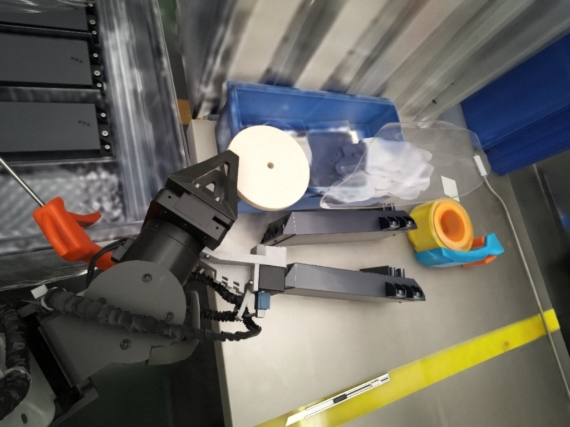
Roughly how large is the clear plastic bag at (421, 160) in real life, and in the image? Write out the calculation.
Real span ≈ 21.3 cm
Edge pixels: (331, 170), (485, 154)
Span in the image = sqrt((485 - 331)^2 + (170 - 154)^2) = 155 px
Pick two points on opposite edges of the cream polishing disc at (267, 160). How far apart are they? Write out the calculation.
Real span ≈ 10.1 cm
Edge pixels: (259, 125), (280, 210)
Span in the image = sqrt((280 - 259)^2 + (210 - 125)^2) = 88 px
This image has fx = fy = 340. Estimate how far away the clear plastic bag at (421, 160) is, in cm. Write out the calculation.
Depth = focal length * real span / span in the image = 340 * 21.3 / 155 = 46.7 cm
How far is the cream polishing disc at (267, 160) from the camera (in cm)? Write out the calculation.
Depth = focal length * real span / span in the image = 340 * 10.1 / 88 = 39.0 cm
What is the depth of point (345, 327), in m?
0.50
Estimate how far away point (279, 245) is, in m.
0.48
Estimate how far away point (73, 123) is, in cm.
52.4
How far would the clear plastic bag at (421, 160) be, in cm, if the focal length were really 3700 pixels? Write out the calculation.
Depth = focal length * real span / span in the image = 3700 * 21.3 / 155 = 508.5 cm
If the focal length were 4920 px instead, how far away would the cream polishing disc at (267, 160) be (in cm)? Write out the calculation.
Depth = focal length * real span / span in the image = 4920 * 10.1 / 88 = 564.7 cm
